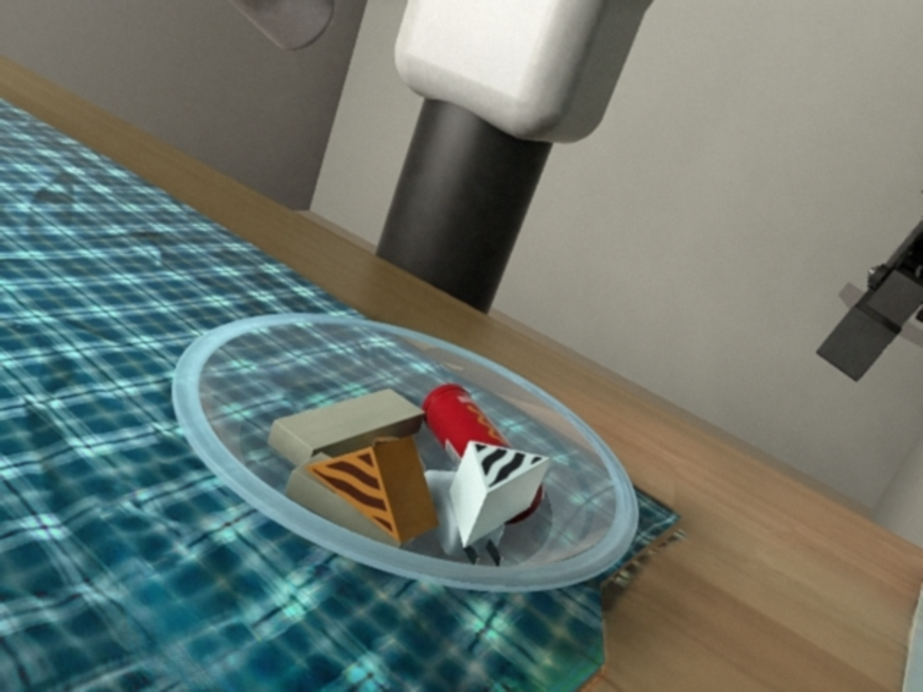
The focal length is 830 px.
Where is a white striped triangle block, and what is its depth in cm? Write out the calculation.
Pixel: (493, 472)
Endpoints: (472, 543), (510, 450)
Apparent span = √((510 − 472)² + (543 − 450)²) = 100 px
Actual span ≈ 4.6 cm
Distance = focal length × actual span / apparent span = 830 × 4.6 / 100 = 38.2 cm
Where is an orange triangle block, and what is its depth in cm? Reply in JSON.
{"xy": [391, 505], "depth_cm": 34.1}
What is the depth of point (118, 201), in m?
0.637
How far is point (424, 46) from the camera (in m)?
0.718
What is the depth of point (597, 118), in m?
0.766
